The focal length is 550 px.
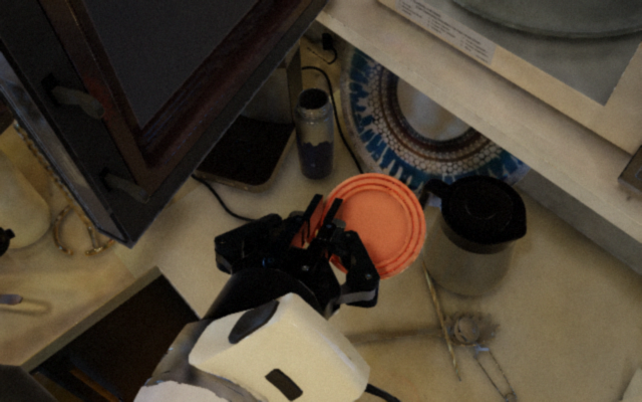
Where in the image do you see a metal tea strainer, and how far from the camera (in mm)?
(467, 326), 904 mm

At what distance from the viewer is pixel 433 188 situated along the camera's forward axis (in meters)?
0.912

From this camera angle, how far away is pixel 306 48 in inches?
53.25

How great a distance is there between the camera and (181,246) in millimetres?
1053

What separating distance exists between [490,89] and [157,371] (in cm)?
41.5

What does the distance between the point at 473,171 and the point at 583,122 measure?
505 mm

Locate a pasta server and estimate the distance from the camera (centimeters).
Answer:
(425, 331), 91.4 centimeters

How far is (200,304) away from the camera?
98.7cm

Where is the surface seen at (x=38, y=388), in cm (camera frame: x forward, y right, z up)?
(31.5, -16.1, -10.7)

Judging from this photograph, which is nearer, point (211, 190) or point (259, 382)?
point (259, 382)

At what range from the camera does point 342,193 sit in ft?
1.596

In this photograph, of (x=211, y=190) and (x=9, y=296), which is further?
(x=211, y=190)

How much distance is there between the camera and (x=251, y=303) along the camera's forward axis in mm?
336

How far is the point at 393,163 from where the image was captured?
1.102 m

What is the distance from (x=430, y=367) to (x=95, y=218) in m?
0.648

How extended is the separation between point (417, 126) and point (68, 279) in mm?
711

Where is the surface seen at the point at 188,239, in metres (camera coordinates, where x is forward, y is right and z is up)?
(1.062, -0.256, -0.074)

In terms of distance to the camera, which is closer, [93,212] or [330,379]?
[330,379]

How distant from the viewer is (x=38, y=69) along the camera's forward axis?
0.997 feet
